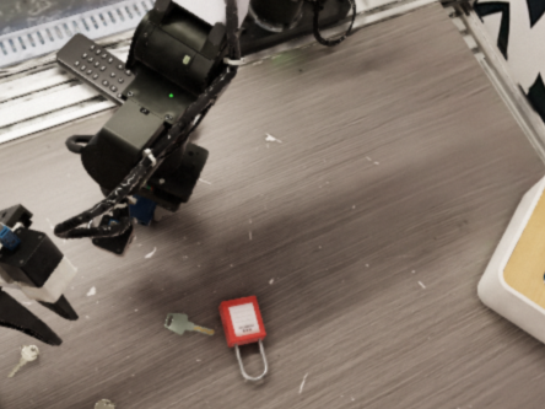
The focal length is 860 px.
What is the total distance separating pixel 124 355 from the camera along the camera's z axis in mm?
875

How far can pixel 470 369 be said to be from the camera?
95.3cm

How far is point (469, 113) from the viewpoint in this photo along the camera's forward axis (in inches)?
43.35

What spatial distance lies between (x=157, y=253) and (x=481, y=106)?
472 mm

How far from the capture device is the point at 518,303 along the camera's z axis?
3.106 feet

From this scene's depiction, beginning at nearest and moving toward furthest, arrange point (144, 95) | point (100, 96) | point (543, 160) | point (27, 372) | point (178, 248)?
point (144, 95), point (27, 372), point (178, 248), point (100, 96), point (543, 160)

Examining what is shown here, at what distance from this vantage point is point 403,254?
0.994 meters

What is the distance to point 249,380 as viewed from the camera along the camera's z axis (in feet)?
2.893

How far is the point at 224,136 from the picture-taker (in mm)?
1007

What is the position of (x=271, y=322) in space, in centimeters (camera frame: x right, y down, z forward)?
(-0.1, 12.8, 92.5)

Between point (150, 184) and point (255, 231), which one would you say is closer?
point (150, 184)

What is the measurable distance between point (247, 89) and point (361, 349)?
0.343 meters

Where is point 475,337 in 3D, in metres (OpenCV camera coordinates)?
(0.232, 0.151, 0.970)

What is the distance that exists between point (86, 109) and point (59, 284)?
1.333 feet

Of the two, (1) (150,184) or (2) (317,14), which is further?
(2) (317,14)

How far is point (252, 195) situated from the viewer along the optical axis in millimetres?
983

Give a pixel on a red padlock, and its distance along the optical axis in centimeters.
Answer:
(242, 327), 89.3 centimeters

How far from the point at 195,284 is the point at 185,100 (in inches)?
9.70
